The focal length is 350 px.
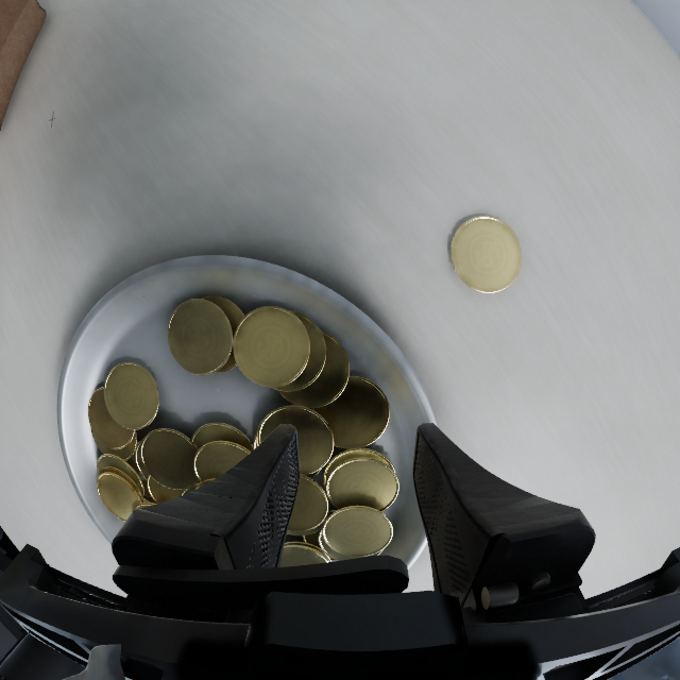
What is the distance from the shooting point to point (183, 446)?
15.0 centimetres

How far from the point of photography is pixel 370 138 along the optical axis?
0.447 feet

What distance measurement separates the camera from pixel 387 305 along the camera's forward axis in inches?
5.76

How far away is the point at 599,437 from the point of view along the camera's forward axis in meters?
0.149

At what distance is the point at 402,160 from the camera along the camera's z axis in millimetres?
137

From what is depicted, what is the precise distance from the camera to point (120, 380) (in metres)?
0.151

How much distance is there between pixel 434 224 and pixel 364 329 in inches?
2.18

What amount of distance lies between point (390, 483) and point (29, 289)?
0.233 metres

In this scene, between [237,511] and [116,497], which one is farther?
[116,497]

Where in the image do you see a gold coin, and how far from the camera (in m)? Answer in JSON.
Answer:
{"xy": [133, 406], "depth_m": 0.151}

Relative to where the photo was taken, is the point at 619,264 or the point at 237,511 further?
the point at 619,264

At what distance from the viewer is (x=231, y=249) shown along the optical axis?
14.6cm

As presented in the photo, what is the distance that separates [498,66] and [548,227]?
0.287ft

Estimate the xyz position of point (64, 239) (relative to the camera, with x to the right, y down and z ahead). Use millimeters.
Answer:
(-154, -56, 149)

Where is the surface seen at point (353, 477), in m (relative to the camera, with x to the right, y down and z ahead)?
(0.006, 0.062, 0.150)

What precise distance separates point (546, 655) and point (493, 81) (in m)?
0.201

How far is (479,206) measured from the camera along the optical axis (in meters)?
0.138

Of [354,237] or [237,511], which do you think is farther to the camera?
[354,237]
